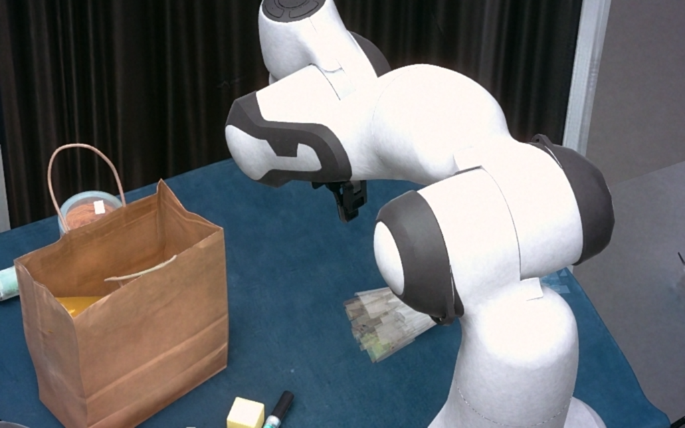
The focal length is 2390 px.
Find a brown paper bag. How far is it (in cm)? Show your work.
Pixel: (154, 337)
Edges: (18, 289), (226, 279)
Apparent size = √((226 - 18)² + (289 - 279)²) = 208 px
True size ≈ 23.9 cm
Distance from the camera = focal length × true size / apparent size = 2390 × 23.9 / 208 = 274.6 cm
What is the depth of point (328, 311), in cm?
291.5
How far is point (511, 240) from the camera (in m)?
2.072
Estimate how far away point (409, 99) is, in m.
2.152
